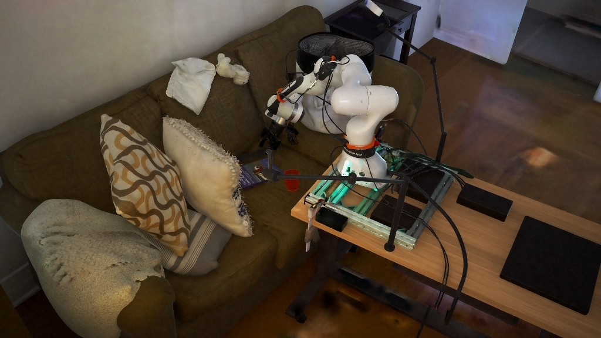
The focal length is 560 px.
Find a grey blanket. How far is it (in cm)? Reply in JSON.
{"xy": [91, 235], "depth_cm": 198.1}
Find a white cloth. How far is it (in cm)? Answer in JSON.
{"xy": [198, 72], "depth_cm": 269.6}
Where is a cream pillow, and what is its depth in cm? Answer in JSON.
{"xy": [202, 163], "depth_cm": 221.4}
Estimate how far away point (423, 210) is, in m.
2.195
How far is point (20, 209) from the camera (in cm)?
212.8
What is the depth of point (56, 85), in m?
2.336
